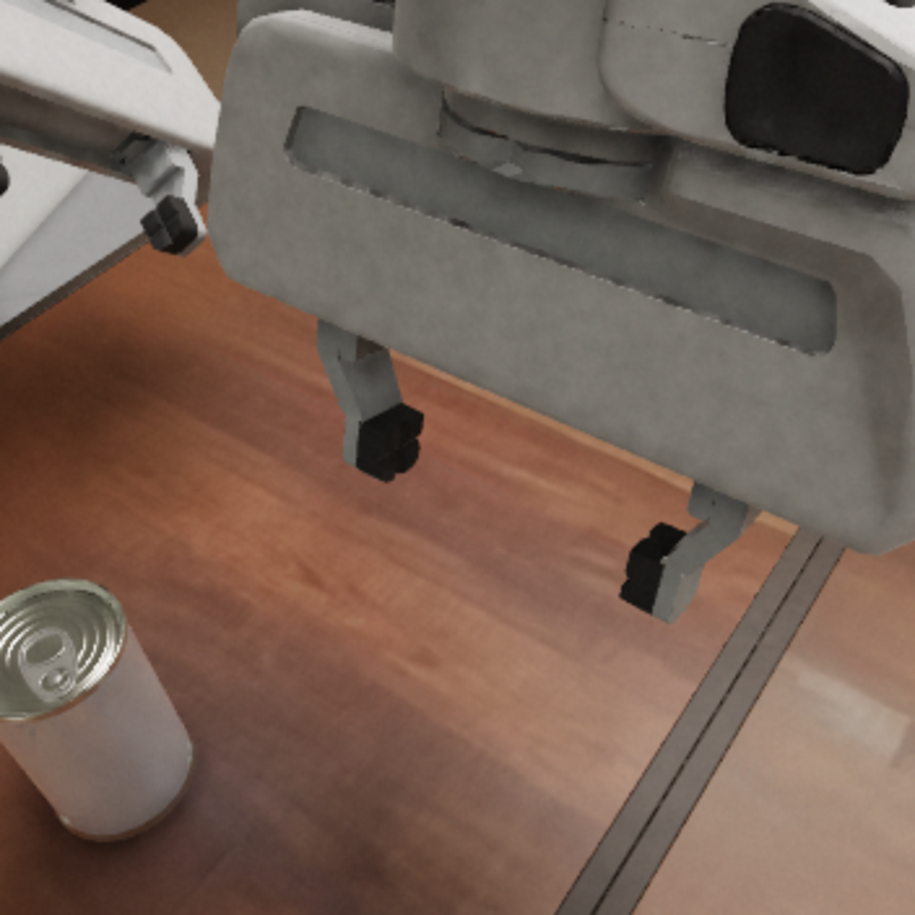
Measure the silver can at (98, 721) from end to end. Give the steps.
Actual size ≈ 10.1 cm
Endpoints: (1, 600), (171, 811)
Size in pixels = sqrt((171 - 1)^2 + (811 - 600)^2) = 271 px
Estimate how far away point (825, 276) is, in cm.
20.7
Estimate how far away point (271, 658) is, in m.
0.446
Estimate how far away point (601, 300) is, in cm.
23.5
